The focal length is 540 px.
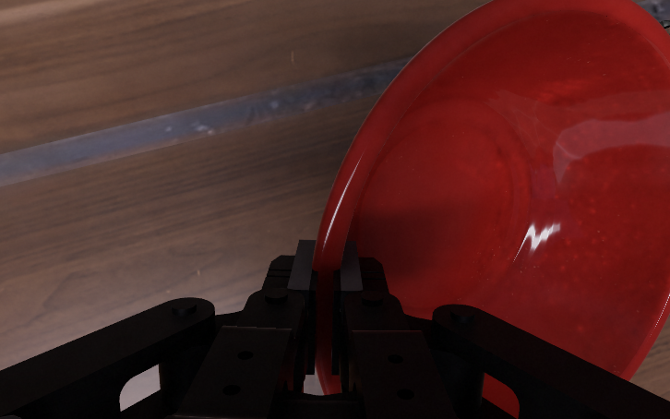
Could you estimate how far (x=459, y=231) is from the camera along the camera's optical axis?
22.2 cm

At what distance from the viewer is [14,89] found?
0.349 m

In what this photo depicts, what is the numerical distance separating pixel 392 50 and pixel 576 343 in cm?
23.7

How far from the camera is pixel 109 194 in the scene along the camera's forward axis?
0.350 m

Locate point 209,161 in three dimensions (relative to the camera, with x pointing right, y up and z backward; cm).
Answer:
(-8.3, 3.2, -35.8)

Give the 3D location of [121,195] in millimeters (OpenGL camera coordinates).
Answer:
(-139, 9, -350)

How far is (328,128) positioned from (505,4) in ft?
0.778

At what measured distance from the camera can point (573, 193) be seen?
8.96 inches

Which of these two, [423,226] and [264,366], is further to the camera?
[423,226]

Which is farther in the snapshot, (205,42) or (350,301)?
(205,42)

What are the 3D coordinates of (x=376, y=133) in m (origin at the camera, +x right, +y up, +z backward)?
(0.010, 0.018, -0.128)

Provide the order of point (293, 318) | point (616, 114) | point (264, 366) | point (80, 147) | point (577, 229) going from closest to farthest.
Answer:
point (264, 366) → point (293, 318) → point (616, 114) → point (577, 229) → point (80, 147)

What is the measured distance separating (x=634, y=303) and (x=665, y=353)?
0.693 ft

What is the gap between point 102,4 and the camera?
1.181ft

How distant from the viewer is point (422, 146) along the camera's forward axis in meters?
0.203

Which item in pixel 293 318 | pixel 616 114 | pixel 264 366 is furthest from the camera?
pixel 616 114

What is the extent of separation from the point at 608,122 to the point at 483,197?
5.5 centimetres

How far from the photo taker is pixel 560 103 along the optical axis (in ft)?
0.677

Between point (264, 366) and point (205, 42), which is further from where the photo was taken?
point (205, 42)

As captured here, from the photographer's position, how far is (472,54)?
0.559 feet

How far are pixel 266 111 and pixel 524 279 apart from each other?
207 millimetres

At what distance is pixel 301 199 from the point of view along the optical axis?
363 millimetres

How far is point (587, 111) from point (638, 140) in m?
0.022
